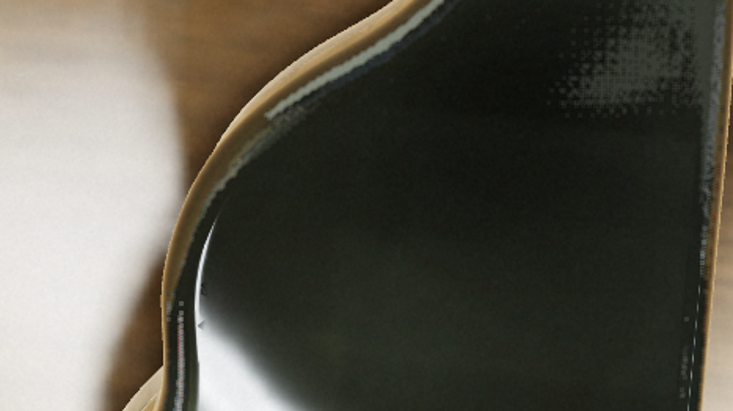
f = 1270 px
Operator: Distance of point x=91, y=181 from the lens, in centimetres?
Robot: Approximately 9.9 centimetres.
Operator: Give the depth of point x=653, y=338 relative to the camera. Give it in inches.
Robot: About 3.4 inches.
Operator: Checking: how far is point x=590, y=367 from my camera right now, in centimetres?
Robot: That's 8.7 centimetres.
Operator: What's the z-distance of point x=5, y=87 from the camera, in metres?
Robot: Around 0.096 metres.
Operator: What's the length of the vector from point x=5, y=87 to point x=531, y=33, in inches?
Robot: I'd say 1.6 inches.
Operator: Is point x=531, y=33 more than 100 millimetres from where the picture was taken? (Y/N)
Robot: N.
